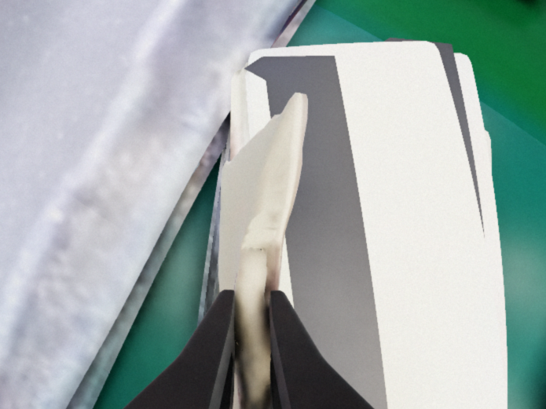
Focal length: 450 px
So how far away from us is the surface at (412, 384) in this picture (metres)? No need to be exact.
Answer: 0.20 metres
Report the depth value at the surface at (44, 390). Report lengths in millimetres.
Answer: 202 millimetres
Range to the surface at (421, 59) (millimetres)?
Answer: 233 millimetres
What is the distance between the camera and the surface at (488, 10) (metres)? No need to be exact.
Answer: 0.29 metres
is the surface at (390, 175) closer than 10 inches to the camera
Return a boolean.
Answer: true
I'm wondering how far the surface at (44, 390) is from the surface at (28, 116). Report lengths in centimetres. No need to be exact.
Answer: 15 centimetres
